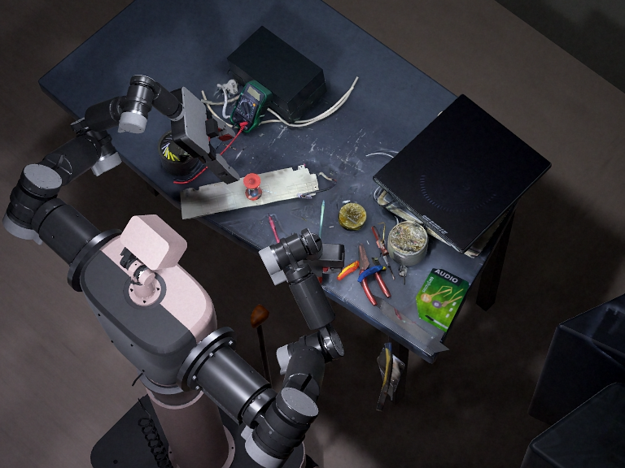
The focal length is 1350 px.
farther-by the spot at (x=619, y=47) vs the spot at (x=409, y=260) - 1.08 metres
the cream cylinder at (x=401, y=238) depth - 3.43 metres
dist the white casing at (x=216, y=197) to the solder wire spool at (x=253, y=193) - 0.10 metres
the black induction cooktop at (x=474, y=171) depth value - 3.43 metres
